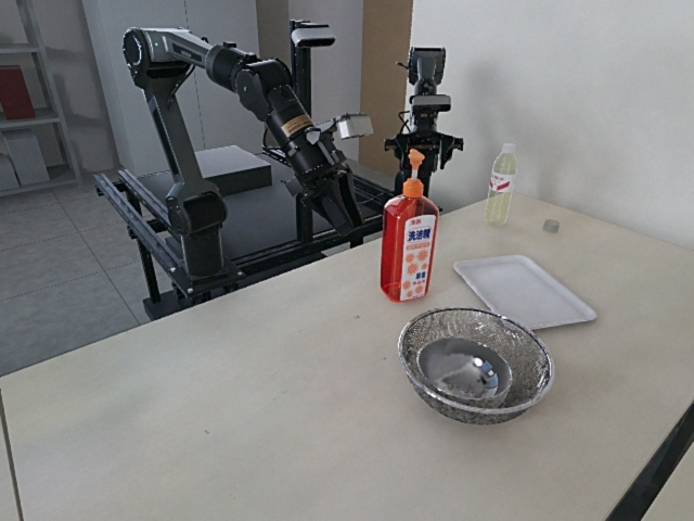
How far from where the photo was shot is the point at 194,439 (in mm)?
608

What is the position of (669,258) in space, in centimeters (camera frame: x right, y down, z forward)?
(77.3, -0.4, 107.9)

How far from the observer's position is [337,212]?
0.61 metres

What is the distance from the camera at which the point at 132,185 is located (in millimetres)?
1361

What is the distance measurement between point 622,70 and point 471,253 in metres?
0.60

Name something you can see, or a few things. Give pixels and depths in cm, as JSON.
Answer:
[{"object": "orange soap bottle", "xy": [414, 225], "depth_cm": 81.1}, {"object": "drink bottle", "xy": [504, 183], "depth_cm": 115.9}, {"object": "silver mesh strainer bowl", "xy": [519, 409], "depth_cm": 56.7}, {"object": "white tray", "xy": [521, 286], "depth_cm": 95.5}]

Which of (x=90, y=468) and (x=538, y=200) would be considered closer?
(x=90, y=468)

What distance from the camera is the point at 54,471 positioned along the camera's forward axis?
22.14 inches

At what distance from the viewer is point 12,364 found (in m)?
1.80

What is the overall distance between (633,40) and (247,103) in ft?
3.31

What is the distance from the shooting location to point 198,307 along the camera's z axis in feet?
2.86

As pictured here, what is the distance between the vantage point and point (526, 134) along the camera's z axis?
1373 mm

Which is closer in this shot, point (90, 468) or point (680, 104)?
point (90, 468)

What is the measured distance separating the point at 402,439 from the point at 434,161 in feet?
2.43

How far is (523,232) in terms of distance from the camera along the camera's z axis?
3.905 feet

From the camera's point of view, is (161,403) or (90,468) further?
(161,403)

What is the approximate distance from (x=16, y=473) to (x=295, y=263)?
0.96 meters

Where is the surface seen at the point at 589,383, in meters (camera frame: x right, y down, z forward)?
(0.384, 0.195, 0.712)
